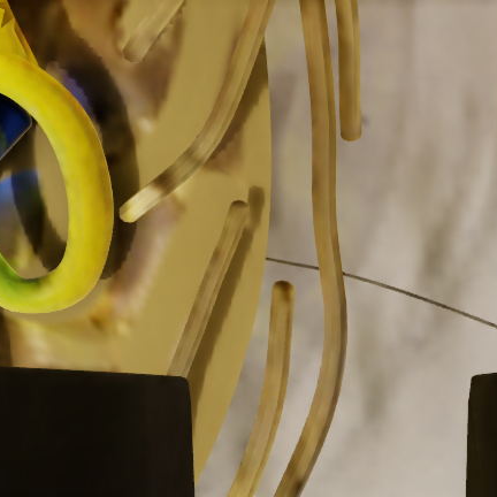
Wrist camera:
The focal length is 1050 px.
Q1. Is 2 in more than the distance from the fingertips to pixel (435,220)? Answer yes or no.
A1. No.

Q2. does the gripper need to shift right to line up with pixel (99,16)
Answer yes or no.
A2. No.

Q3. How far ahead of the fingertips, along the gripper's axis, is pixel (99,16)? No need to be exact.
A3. 8 cm.

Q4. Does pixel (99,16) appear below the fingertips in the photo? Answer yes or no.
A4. No.

